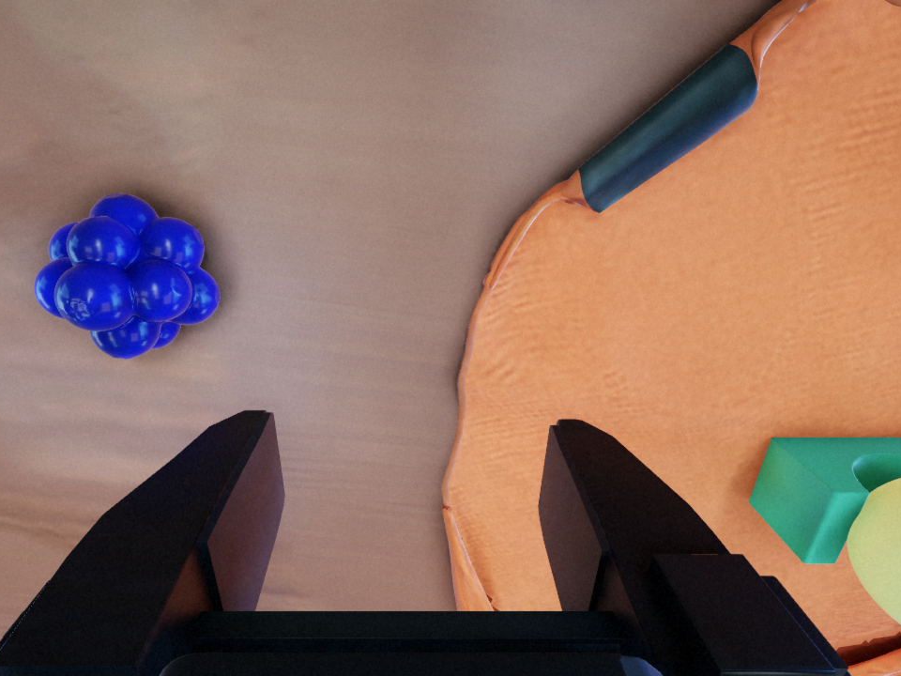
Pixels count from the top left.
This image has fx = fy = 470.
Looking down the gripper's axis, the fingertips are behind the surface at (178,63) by seven centimetres.
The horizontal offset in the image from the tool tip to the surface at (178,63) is six centimetres left.
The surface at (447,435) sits eight centimetres from the gripper's fingertips.
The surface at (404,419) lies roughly eight centimetres from the fingertips.
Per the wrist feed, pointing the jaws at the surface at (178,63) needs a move up.
